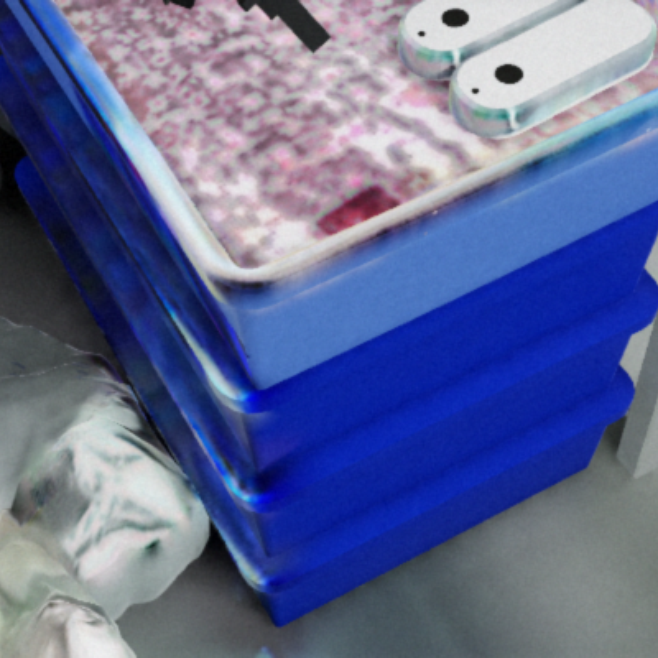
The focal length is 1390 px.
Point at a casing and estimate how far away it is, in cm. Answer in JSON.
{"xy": [593, 38], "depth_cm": 102.4}
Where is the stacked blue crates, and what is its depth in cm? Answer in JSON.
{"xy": [454, 397], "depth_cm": 120.9}
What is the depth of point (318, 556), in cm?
129.5
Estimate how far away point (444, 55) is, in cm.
102.2
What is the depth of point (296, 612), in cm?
140.6
